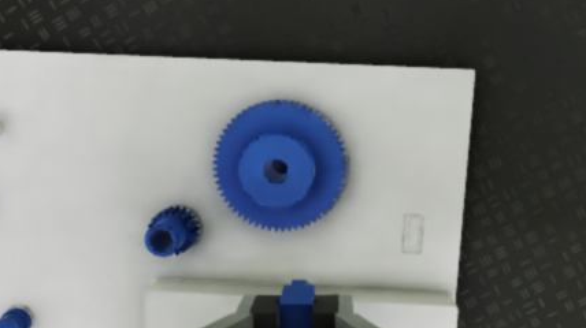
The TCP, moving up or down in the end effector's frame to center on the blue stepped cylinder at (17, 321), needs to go 3.0 cm down.
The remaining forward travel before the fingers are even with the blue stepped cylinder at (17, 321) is 4.8 cm.
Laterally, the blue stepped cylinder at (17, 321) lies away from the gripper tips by 14.7 cm left.
